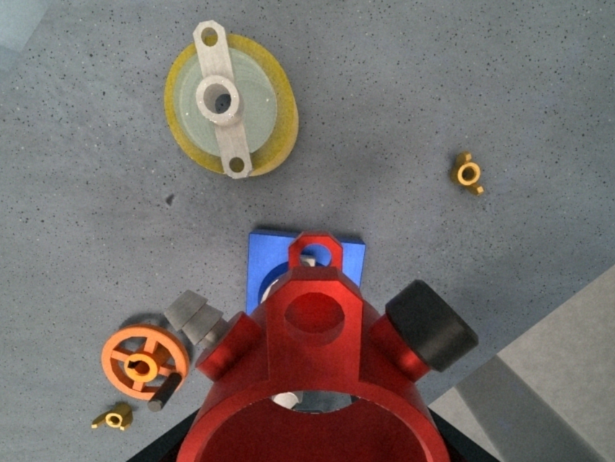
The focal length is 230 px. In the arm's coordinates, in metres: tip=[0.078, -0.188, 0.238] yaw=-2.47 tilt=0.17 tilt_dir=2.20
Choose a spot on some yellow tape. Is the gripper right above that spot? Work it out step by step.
Yellow tape: pixel (280, 138)
Going straight down, the gripper lands at: (318, 262)
Gap right in the picture ≈ -0.032 m
Gap up in the picture ≈ 0.117 m
Picture right, in the arm's axes = (cos(yaw), sin(yaw)) = (cos(-2.47), sin(-2.47)) = (-0.783, -0.622)
Picture up, in the arm's axes = (-sin(yaw), cos(yaw)) = (0.622, -0.783)
Move = gap right × picture right + gap up × picture up = -0.032 × (-0.783, -0.622) + 0.117 × (0.622, -0.783) = (0.098, -0.072) m
New position = tip + move = (0.078, -0.188) + (0.098, -0.072) = (0.176, -0.260) m
Length of the move = √(0.098² + (-0.072)²) = 0.122 m
Lined up (within 0.02 m)? 0.122 ≥ 0.02, so no
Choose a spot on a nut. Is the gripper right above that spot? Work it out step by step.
Nut: pixel (455, 176)
Going straight down, the gripper lands at: (318, 262)
Gap right in the picture ≈ 0.140 m
Gap up in the picture ≈ 0.087 m
Picture right, in the arm's axes = (cos(yaw), sin(yaw)) = (cos(-2.47), sin(-2.47)) = (-0.783, -0.622)
Picture up, in the arm's axes = (-sin(yaw), cos(yaw)) = (0.622, -0.783)
Move = gap right × picture right + gap up × picture up = 0.140 × (-0.783, -0.622) + 0.087 × (0.622, -0.783) = (-0.056, -0.155) m
New position = tip + move = (0.078, -0.188) + (-0.056, -0.155) = (0.022, -0.343) m
Length of the move = √((-0.056)² + (-0.155)²) = 0.165 m
Lined up (within 0.02 m)? 0.165 ≥ 0.02, so no
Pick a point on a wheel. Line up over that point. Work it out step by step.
Wheel: pixel (161, 339)
Going straight down, the gripper lands at: (318, 262)
Gap right in the picture ≈ -0.174 m
Gap up in the picture ≈ -0.090 m
Picture right, in the arm's axes = (cos(yaw), sin(yaw)) = (cos(-2.47), sin(-2.47)) = (-0.783, -0.622)
Picture up, in the arm's axes = (-sin(yaw), cos(yaw)) = (0.622, -0.783)
Move = gap right × picture right + gap up × picture up = -0.174 × (-0.783, -0.622) + (-0.090) × (0.622, -0.783) = (0.080, 0.179) m
New position = tip + move = (0.078, -0.188) + (0.080, 0.179) = (0.158, -0.009) m
Length of the move = √(0.080² + 0.179²) = 0.196 m
Lined up before moving (within 0.02 m)? 0.196 ≥ 0.02, so no
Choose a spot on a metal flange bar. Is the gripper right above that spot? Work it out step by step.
Metal flange bar: pixel (215, 73)
Going straight down, the gripper lands at: (318, 262)
Gap right in the picture ≈ -0.078 m
Gap up in the picture ≈ 0.163 m
Picture right, in the arm's axes = (cos(yaw), sin(yaw)) = (cos(-2.47), sin(-2.47)) = (-0.783, -0.622)
Picture up, in the arm's axes = (-sin(yaw), cos(yaw)) = (0.622, -0.783)
Move = gap right × picture right + gap up × picture up = -0.078 × (-0.783, -0.622) + 0.163 × (0.622, -0.783) = (0.162, -0.079) m
New position = tip + move = (0.078, -0.188) + (0.162, -0.079) = (0.240, -0.267) m
Length of the move = √(0.162² + (-0.079)²) = 0.180 m
Lined up (within 0.02 m)? 0.180 ≥ 0.02, so no
